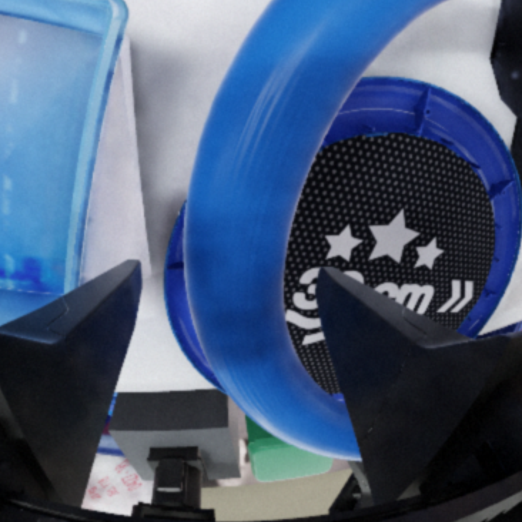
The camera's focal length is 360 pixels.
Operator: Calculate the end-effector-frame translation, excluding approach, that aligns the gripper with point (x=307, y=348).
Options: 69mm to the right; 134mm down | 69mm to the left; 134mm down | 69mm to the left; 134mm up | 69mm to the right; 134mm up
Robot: 69mm to the right; 134mm down
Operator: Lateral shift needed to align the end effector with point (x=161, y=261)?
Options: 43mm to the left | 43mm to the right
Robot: 43mm to the left
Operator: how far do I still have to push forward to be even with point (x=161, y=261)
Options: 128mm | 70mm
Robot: 128mm
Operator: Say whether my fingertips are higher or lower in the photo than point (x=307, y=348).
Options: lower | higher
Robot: higher
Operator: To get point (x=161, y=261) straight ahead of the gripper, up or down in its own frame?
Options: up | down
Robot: down
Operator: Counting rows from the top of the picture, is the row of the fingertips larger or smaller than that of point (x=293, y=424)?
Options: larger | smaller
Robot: smaller
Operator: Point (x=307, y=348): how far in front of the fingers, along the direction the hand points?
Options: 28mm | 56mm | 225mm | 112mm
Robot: 112mm
